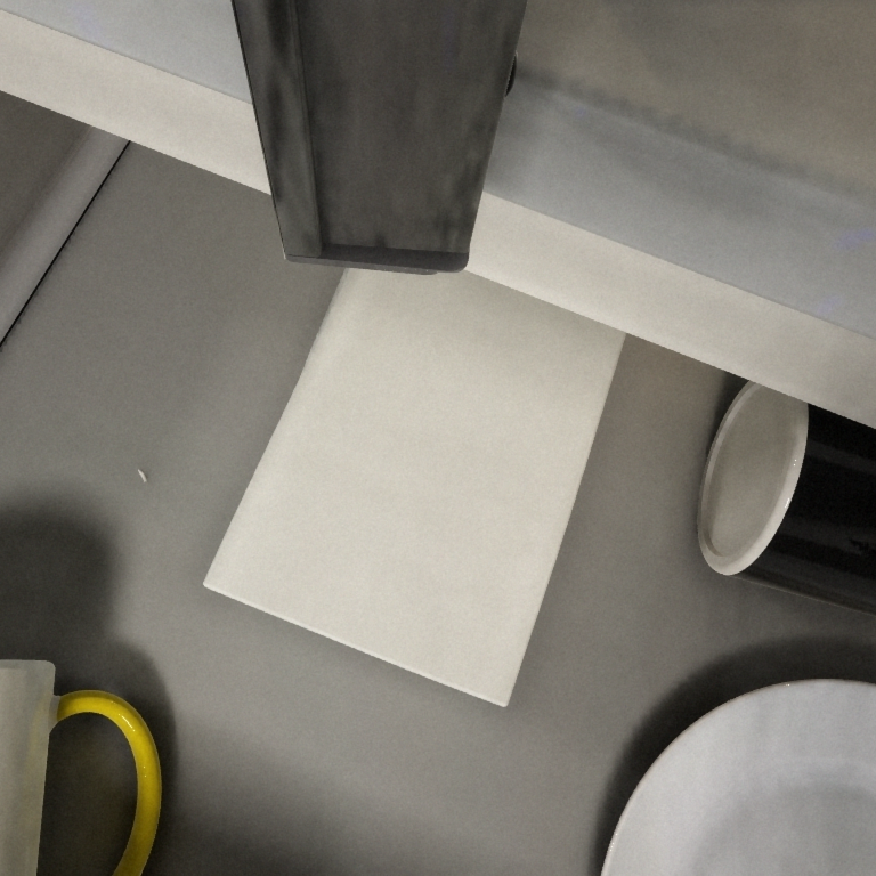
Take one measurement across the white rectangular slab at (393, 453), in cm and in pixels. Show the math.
Physical size ~ 10.7 cm
Endpoints: (284, 411), (568, 521)
Size in the image = sqrt((568 - 284)**2 + (521 - 411)**2) = 305 px
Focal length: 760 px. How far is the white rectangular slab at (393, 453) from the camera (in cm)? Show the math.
Depth = focal length * physical size / size in the image = 760 * 10.7 / 305 = 26.7 cm
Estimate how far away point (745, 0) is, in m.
0.140
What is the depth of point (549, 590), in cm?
30.6
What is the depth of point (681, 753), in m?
0.272
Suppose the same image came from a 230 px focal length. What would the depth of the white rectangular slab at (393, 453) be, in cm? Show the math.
Depth = focal length * physical size / size in the image = 230 * 10.7 / 305 = 8.1 cm
